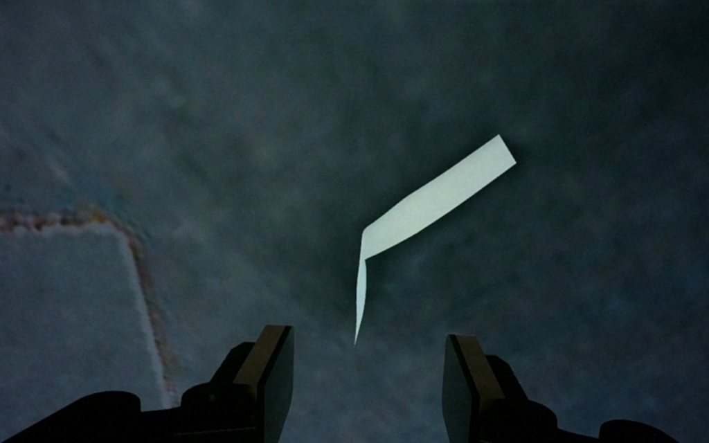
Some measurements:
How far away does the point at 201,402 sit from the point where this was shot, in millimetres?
About 107 mm
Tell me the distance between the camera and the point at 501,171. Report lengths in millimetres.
About 147 mm
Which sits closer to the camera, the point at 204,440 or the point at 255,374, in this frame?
The point at 204,440
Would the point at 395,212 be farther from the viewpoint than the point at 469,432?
Yes
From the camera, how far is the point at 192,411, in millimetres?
About 103 mm
